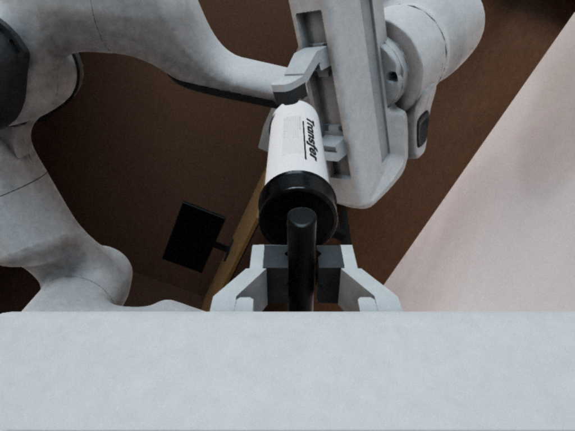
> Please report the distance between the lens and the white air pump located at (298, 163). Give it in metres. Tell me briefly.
0.212 metres or so.
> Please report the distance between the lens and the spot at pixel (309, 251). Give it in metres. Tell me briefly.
0.154 metres or so.
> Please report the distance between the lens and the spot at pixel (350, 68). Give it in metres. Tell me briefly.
0.313 metres or so.
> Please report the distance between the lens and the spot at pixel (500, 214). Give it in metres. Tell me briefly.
0.448 metres or so.
